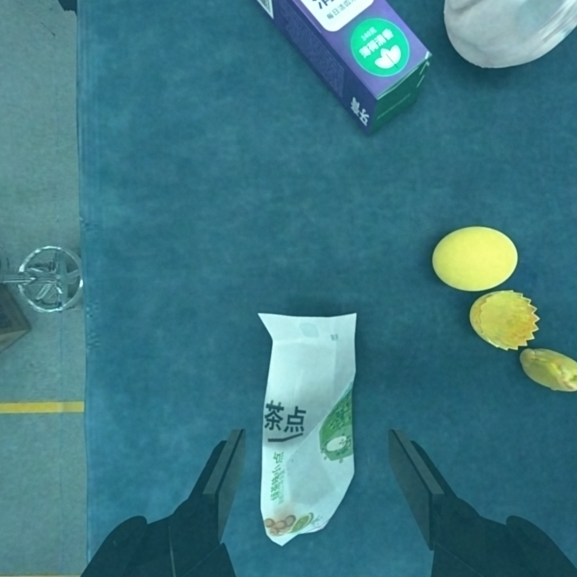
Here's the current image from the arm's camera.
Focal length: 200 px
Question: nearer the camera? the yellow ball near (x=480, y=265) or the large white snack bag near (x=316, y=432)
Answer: the yellow ball

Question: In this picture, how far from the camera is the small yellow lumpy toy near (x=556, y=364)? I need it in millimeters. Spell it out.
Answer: one hundred forty-three millimetres

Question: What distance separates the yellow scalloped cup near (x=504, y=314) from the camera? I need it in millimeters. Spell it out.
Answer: one hundred sixty-one millimetres

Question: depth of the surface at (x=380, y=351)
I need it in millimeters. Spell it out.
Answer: one hundred seventy-nine millimetres

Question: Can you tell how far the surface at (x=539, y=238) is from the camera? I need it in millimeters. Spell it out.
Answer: one hundred fifty-eight millimetres

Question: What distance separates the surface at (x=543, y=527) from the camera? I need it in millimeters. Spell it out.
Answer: one hundred seventy-seven millimetres

